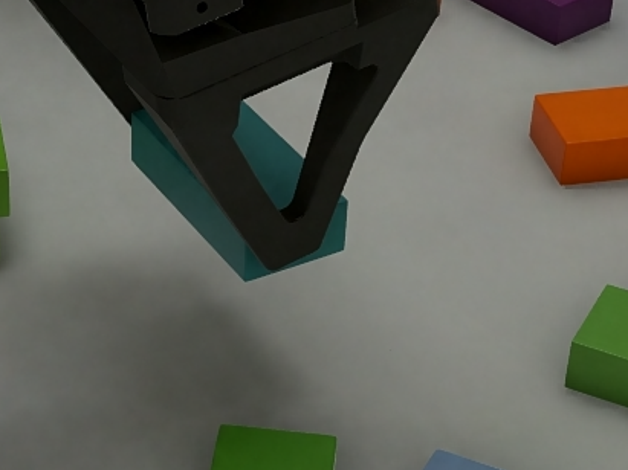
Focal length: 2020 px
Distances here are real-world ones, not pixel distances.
Query: Estimate the distance that separates the spot at pixel <174, 26> and the spot at pixel <598, 411>. No need to be exact. Tell me briefly.
Result: roughly 17 cm
Query: Estimate the camera's range to the spot at pixel <598, 411>. No need to be exact. Tell me briefly.
Result: I'd say 51 cm.
Query: What's the 3D distance the spot at pixel <483, 131> to the purple block at <575, 0>? No need to be exact. Tell me briefly.
Result: I'd say 7 cm.
